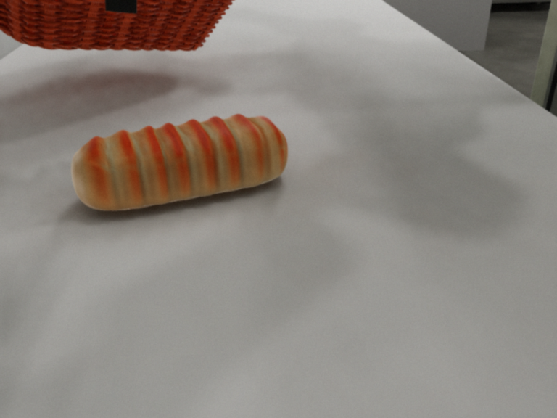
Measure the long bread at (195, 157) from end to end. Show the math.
Actual size ≈ 13.9 cm
Endpoints: (71, 178), (287, 143)
Apparent size = √((287 − 71)² + (178 − 143)²) = 219 px
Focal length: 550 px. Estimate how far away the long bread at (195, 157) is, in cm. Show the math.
Depth = focal length × actual size / apparent size = 550 × 13.9 / 219 = 34.9 cm
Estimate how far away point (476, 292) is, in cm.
28.0
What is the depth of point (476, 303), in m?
0.272
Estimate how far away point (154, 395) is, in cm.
22.5
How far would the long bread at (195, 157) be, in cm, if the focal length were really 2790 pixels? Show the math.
Depth = focal length × actual size / apparent size = 2790 × 13.9 / 219 = 177.1 cm
